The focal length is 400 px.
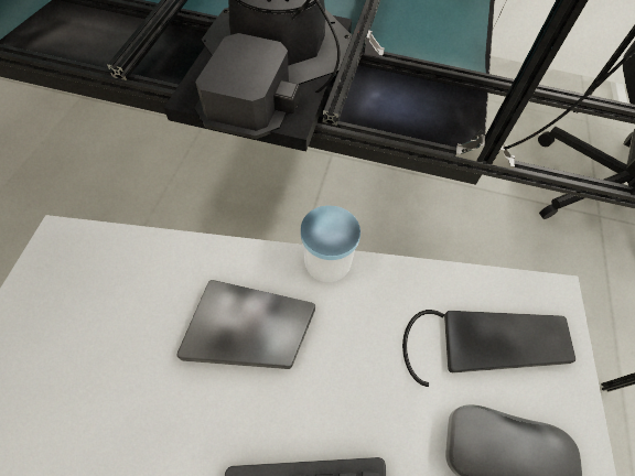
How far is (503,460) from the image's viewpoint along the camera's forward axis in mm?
333

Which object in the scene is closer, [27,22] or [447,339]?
[447,339]

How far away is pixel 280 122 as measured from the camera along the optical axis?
19.80 inches

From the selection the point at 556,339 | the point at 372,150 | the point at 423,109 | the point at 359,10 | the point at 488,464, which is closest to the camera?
the point at 488,464

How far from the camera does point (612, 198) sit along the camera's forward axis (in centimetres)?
50.3

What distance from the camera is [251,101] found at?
17.99 inches

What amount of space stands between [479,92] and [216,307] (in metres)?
0.499

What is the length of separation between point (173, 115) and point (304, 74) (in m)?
0.181

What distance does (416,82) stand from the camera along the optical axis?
2.020ft

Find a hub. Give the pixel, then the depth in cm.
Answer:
[499, 334], 41.9 cm

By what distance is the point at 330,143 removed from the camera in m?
0.559

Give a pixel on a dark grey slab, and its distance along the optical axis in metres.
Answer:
(213,337), 0.408 metres

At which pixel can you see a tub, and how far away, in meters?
(326, 246), 0.400 meters

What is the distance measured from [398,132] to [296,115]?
0.486 feet

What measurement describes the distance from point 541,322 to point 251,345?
1.021 feet

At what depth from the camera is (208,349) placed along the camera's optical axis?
1.317ft

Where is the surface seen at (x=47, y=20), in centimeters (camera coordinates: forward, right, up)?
(65.8, -42.0, 34.1)

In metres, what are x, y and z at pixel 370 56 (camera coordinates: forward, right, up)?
(0.612, 0.083, 0.278)

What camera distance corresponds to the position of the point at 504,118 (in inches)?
17.51

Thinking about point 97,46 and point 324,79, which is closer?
point 324,79
